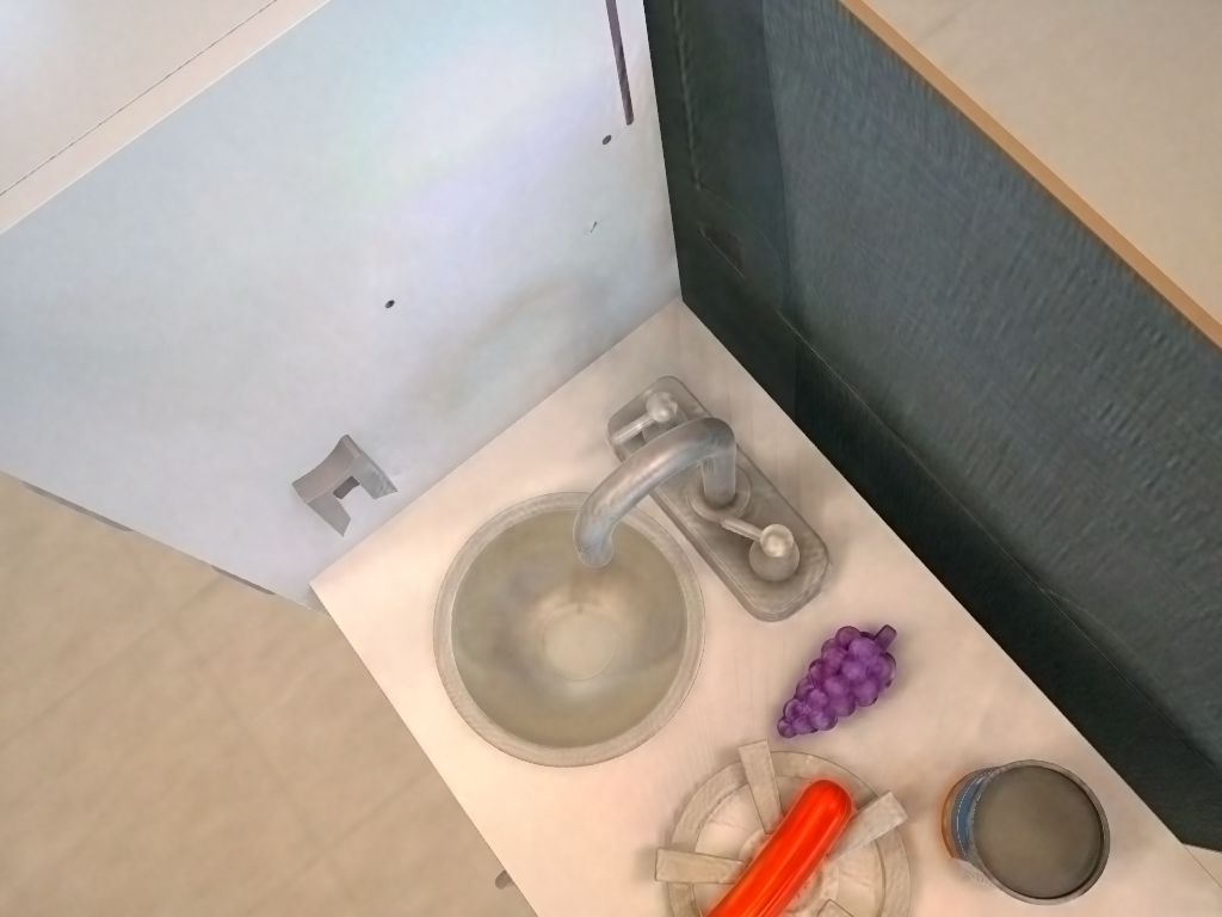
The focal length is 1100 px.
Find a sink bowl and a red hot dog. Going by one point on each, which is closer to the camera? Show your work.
Sink bowl: pixel (598, 659), depth ≈ 70.1 cm
Red hot dog: pixel (829, 807), depth ≈ 56.2 cm
Comparison: 56.2 < 70.1
Closer: red hot dog
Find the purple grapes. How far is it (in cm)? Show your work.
Position in the image: (861, 664)
Edges: (811, 732), (882, 626)
Size in pixels = √((882 − 811)² + (732 − 626)²) = 128 px
Physical size ≈ 7.0 cm
Distance = focal length × physical size / size in pixels = 1100 × 7.0 / 128 = 60.2 cm
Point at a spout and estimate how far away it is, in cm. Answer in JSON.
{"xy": [670, 461], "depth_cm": 50.9}
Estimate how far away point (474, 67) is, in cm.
41.0
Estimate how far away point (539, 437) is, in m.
0.69
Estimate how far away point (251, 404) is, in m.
0.49
